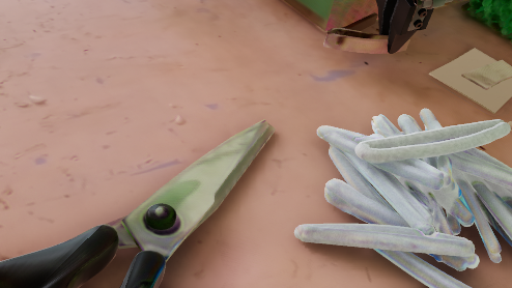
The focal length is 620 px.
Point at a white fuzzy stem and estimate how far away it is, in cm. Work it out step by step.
Location: (402, 235)
Opposite edges: (295, 229), (473, 245)
Apparent span = √((473 - 295)² + (245 - 229)²) = 179 px
Real span ≈ 8.5 cm
Distance = focal length · real span / apparent span = 620 · 8.5 / 179 = 29.4 cm
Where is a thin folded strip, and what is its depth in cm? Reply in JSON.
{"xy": [377, 44], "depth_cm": 42.5}
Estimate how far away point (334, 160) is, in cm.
34.0
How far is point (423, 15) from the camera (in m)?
0.390
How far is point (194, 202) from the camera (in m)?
0.284
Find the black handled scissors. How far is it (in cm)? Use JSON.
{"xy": [161, 236], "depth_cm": 26.3}
